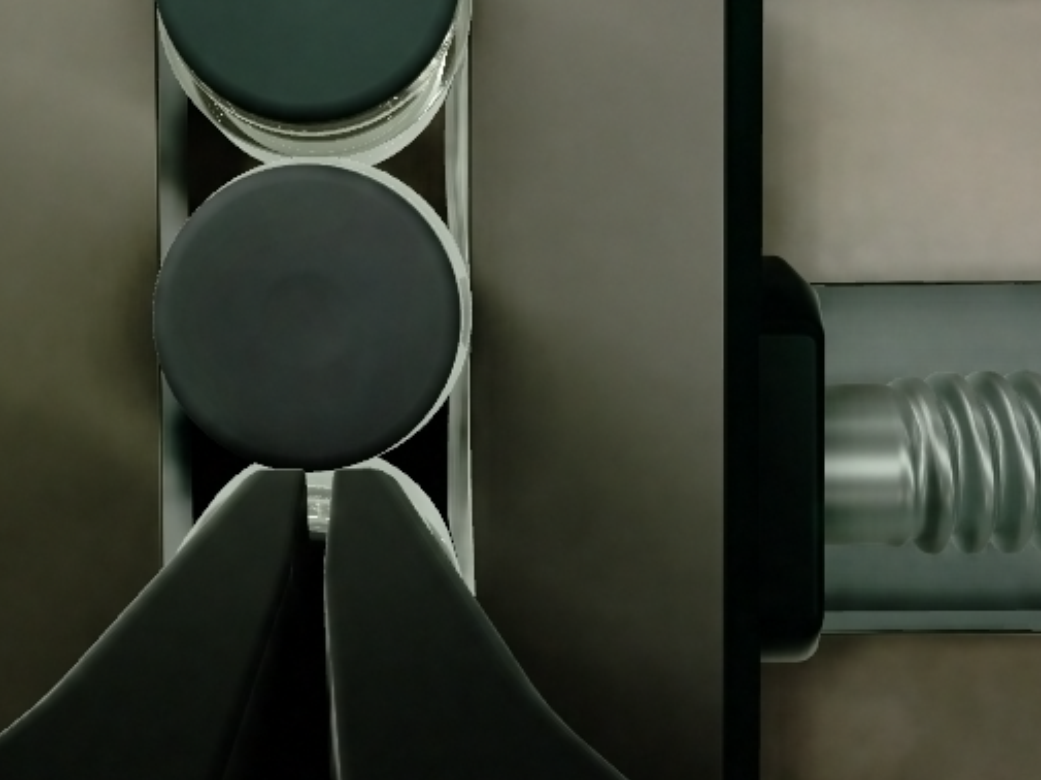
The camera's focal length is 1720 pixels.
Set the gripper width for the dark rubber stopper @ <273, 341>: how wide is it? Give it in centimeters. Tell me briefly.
Roughly 1.9 cm.
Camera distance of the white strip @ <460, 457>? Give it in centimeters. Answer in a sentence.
The white strip @ <460, 457> sits about 11.9 cm away.
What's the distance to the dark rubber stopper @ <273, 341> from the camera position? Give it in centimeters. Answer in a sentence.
I'd say 10.4 cm.
